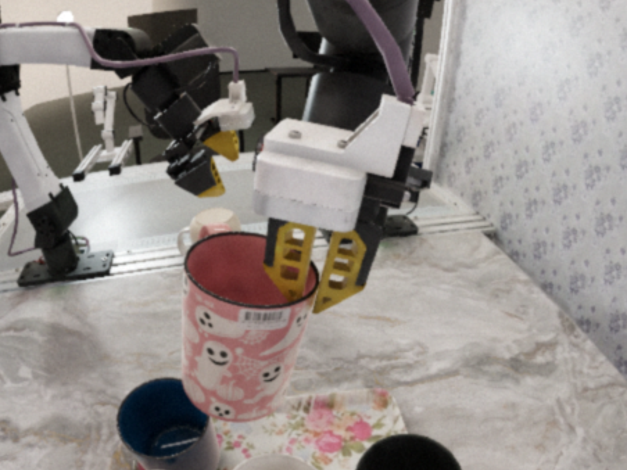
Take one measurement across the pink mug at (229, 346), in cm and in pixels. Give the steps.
Physical size: about 13.8 cm
Edges: (209, 415), (262, 234)
Apparent size = sqrt((262 - 209)^2 + (415 - 234)^2) = 189 px
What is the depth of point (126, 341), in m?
0.482
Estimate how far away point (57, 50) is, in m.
0.366
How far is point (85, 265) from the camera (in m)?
0.602
